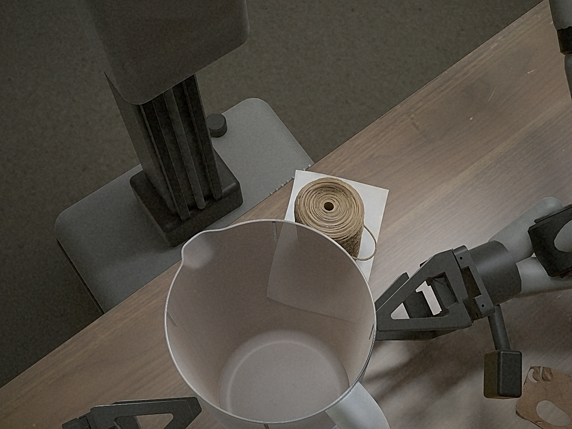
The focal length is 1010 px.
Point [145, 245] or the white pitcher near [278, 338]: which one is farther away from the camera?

point [145, 245]

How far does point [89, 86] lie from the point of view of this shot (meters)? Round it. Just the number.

2.2

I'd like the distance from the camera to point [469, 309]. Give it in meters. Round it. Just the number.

0.9

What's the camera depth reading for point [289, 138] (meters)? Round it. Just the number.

1.9

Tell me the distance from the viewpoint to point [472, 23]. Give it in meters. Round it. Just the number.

2.2

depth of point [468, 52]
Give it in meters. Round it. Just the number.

2.2

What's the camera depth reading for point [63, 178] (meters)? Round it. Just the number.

2.1

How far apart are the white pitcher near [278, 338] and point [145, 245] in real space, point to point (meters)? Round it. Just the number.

0.8

